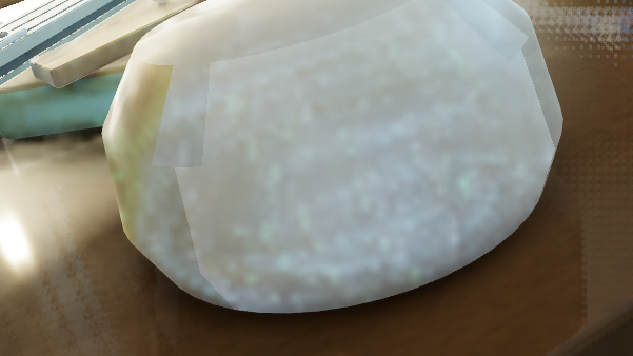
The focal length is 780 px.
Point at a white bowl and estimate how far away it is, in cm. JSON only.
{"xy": [314, 204], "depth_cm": 21.0}
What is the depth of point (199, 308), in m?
0.249
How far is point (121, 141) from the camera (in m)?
0.248
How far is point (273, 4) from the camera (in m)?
0.253
